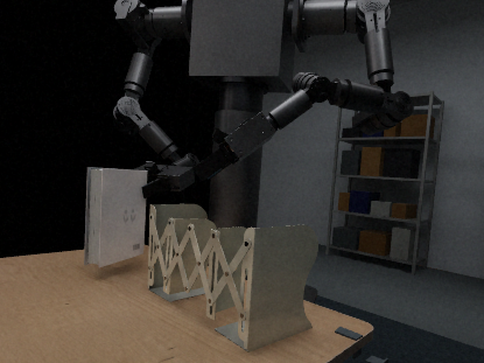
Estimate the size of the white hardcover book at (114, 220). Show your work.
Actual span ≈ 20.9 cm
Edge pixels: (113, 263), (117, 169)
Span in the image = sqrt((117 - 113)^2 + (263 - 169)^2) = 94 px
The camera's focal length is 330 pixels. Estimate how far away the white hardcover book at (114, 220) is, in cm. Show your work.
Distance from the camera = focal length * actual span / span in the image = 330 * 20.9 / 94 = 73.4 cm
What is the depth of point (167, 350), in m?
0.449
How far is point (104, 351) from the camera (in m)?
0.434
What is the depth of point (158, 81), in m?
2.062
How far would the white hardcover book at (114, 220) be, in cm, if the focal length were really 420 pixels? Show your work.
Distance from the camera = focal length * actual span / span in the image = 420 * 20.9 / 94 = 93.4 cm
